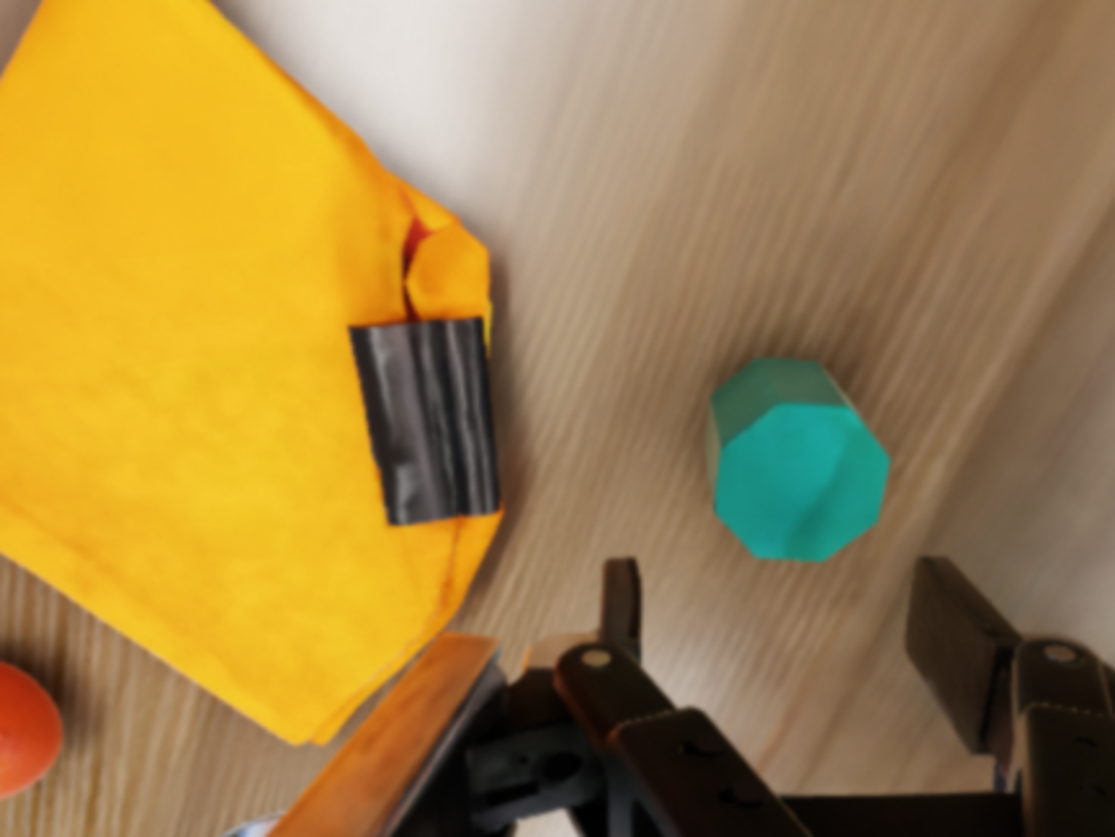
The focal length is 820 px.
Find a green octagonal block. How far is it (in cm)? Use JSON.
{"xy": [799, 472], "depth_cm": 18.1}
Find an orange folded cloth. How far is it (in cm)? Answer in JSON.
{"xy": [140, 176], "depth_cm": 17.3}
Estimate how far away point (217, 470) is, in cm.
20.3
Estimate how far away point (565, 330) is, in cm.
20.8
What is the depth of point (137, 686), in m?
0.256
